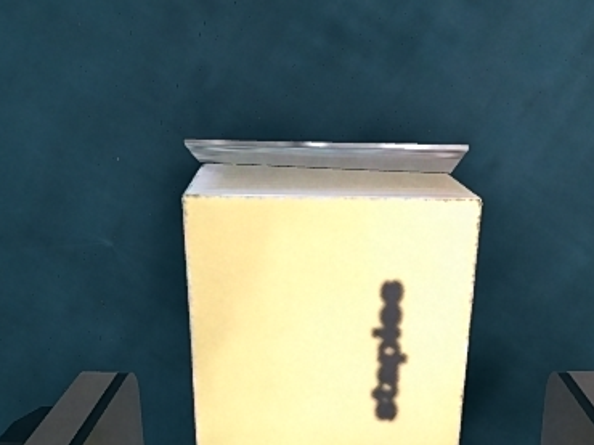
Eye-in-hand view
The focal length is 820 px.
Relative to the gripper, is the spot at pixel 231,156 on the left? yes
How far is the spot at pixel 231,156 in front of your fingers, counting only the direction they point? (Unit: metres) 0.009 m
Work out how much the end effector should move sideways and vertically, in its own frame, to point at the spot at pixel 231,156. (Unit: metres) left: 0.015 m, up: 0.039 m
